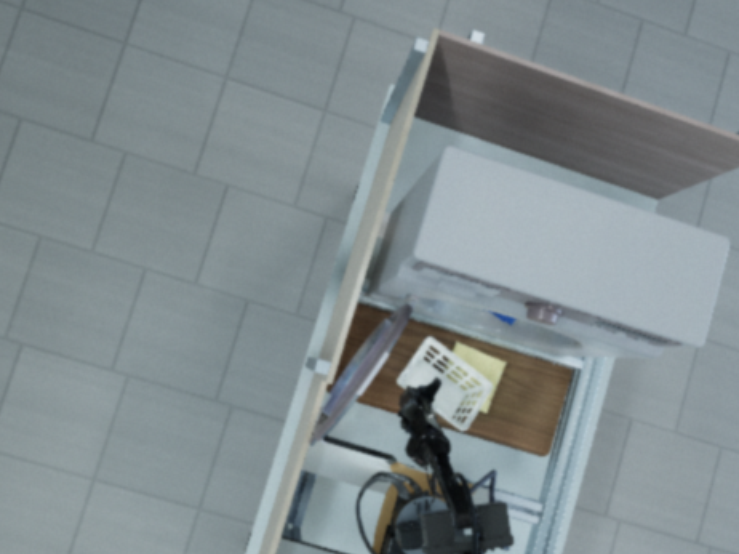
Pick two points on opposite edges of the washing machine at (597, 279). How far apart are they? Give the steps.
Actual span ~ 47.3 cm
Edge pixels: (390, 215), (711, 314)
Apparent span = sqrt((711 - 390)**2 + (314 - 215)**2) = 336 px
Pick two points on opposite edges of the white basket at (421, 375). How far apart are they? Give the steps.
Actual span ~ 14.6 cm
Edge pixels: (412, 358), (479, 409)
Apparent span = sqrt((479 - 412)**2 + (409 - 358)**2) = 84 px
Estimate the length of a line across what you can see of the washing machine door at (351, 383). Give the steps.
Actual span ~ 25.5 cm
Edge pixels: (310, 446), (406, 302)
Apparent span = sqrt((406 - 310)**2 + (446 - 302)**2) = 173 px
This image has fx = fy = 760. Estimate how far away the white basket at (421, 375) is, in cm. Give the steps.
Depth = focal length * actual span / apparent span = 760 * 14.6 / 84 = 132.1 cm
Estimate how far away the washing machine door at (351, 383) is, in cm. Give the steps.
Depth = focal length * actual span / apparent span = 760 * 25.5 / 173 = 112.0 cm
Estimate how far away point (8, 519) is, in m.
2.10
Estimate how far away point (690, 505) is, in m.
2.33
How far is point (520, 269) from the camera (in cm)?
91.2
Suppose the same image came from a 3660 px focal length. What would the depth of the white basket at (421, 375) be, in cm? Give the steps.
Depth = focal length * actual span / apparent span = 3660 * 14.6 / 84 = 636.1 cm
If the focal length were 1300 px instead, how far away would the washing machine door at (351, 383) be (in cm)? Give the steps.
Depth = focal length * actual span / apparent span = 1300 * 25.5 / 173 = 191.6 cm
